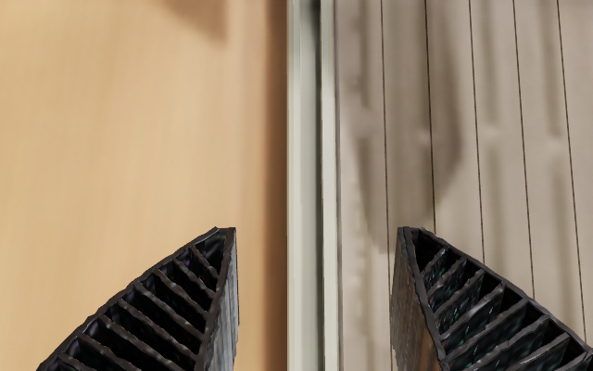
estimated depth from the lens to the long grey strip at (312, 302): 5.1 in
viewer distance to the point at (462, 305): 3.5 in
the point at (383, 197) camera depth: 5.1 in
